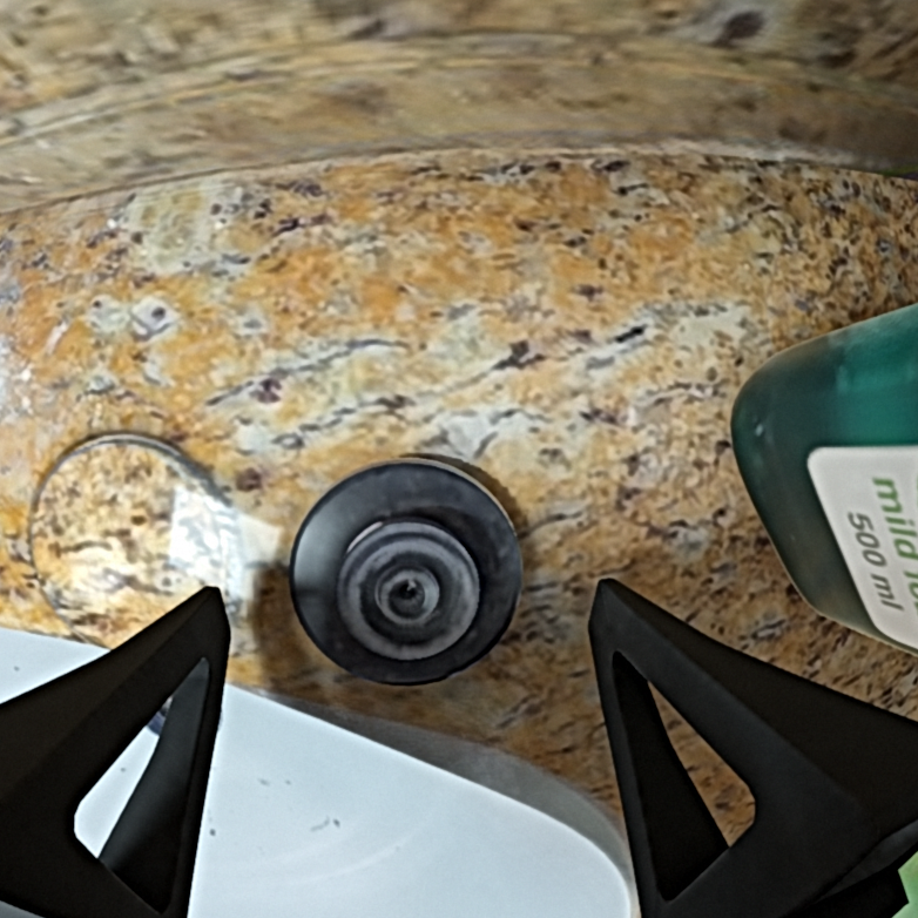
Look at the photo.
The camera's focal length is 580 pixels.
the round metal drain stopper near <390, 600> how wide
~47 millimeters
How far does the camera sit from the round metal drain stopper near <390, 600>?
~100 millimeters
